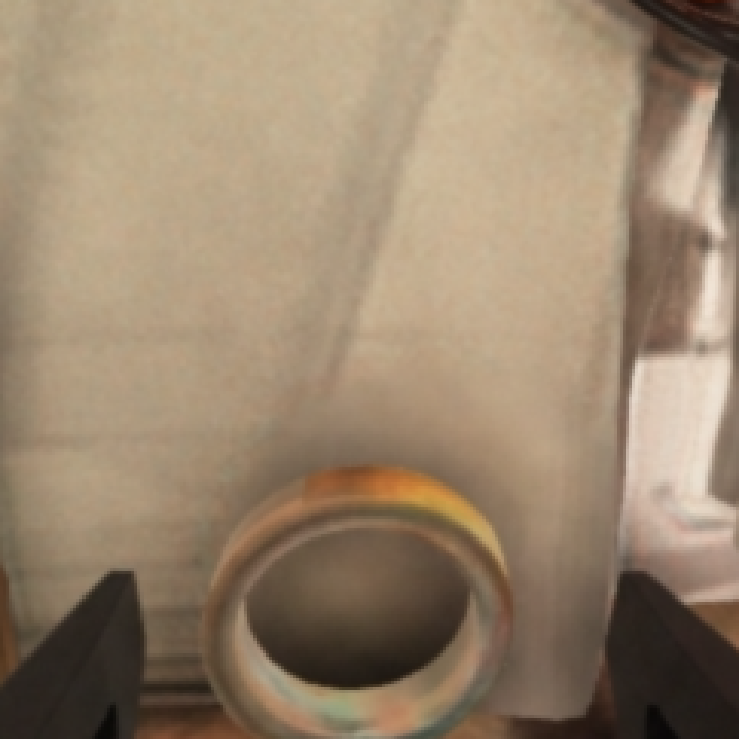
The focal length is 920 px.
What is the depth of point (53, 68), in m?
0.116
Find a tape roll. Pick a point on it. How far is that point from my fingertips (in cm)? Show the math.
Where the fingertips would meet: pixel (376, 607), depth ≈ 11.4 cm
Tape roll: pixel (322, 737), depth ≈ 12.2 cm
Forward = object depth - fingertip depth = 12.2 - 11.4 = 0.8 cm
Right of the fingertips ≈ -0.7 cm
Down from the fingertips ≈ 2.0 cm
Total distance = √(forward² + right² + down²) = √(0.8² + (-0.7)² + 2.0²) = 2.3 cm
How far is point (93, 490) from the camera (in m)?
0.131
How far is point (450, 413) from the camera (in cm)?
12.5
